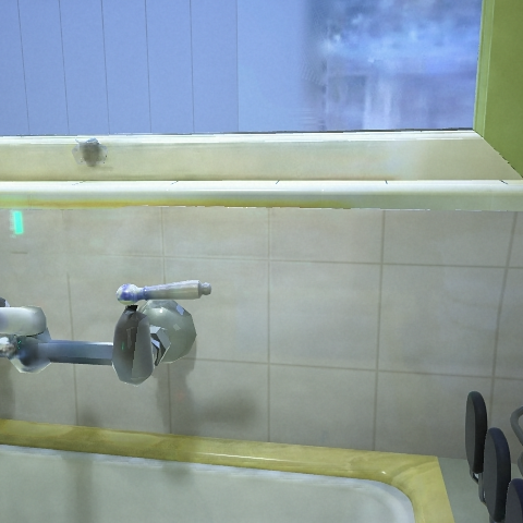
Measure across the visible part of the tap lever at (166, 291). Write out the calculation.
Real span ~ 8.5 cm
Endpoints: (116, 295), (212, 289)
Apparent span = sqrt((212 - 116)**2 + (295 - 289)**2) = 96 px
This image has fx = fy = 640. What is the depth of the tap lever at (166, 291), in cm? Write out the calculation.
Distance from the camera = focal length * real span / apparent span = 640 * 8.5 / 96 = 56.7 cm
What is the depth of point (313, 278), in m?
0.630
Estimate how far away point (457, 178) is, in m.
0.638
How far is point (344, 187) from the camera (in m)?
0.606
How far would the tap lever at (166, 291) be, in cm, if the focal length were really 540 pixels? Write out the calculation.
Distance from the camera = focal length * real span / apparent span = 540 * 8.5 / 96 = 47.8 cm
